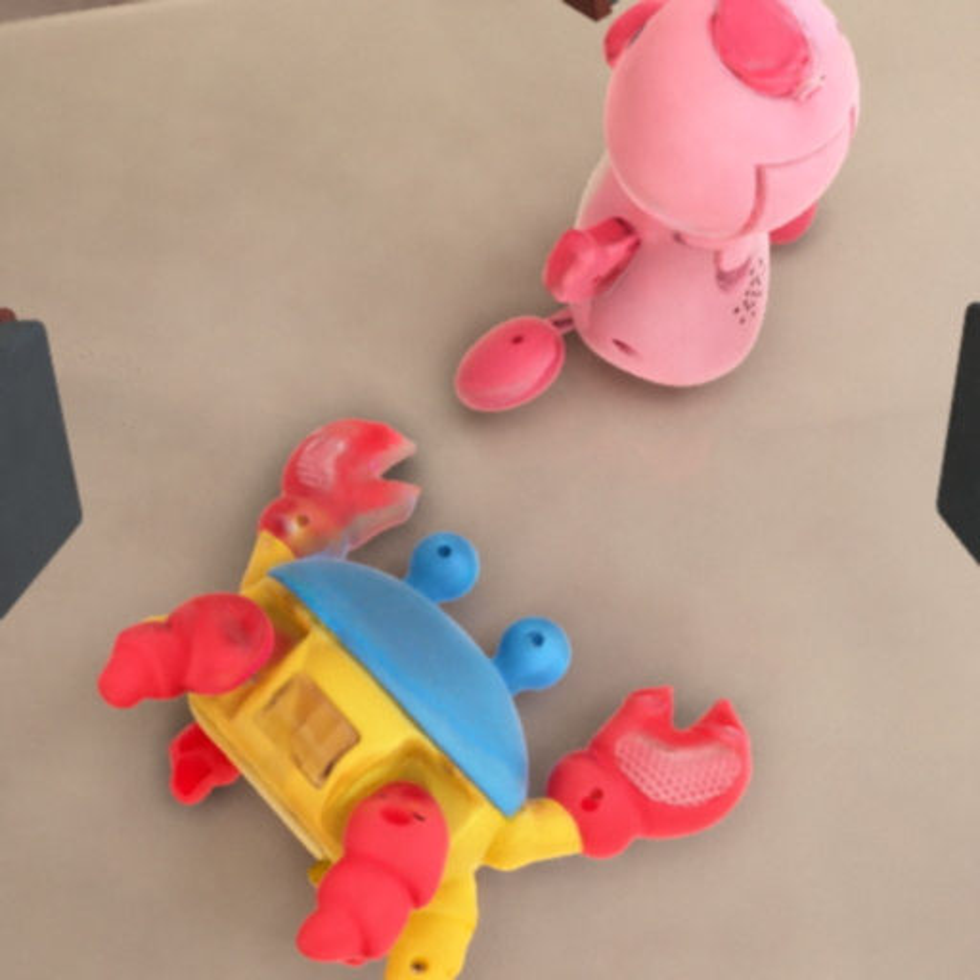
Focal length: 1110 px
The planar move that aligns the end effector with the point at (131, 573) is 0.132 m to the left and 0.152 m down.
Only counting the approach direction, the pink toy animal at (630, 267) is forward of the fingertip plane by 0.238 m.
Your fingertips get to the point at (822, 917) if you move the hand 0.098 m to the right, 0.229 m down and 0.157 m forward.
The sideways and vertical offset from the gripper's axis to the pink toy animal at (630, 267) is 0.036 m to the right and 0.045 m down.
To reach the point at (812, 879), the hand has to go right.
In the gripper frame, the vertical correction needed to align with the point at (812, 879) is 0.221 m down.
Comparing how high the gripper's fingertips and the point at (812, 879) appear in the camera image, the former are higher.
